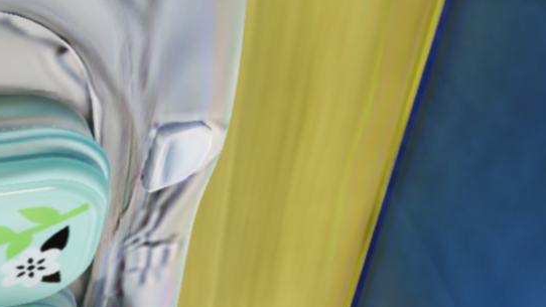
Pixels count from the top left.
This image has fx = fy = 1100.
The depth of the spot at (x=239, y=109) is 476 mm.
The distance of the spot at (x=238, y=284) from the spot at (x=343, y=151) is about 103 mm.
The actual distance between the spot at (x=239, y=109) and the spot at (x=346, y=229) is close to 138 mm.
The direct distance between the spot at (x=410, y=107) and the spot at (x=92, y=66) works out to 220 mm.
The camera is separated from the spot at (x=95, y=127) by 372 mm.
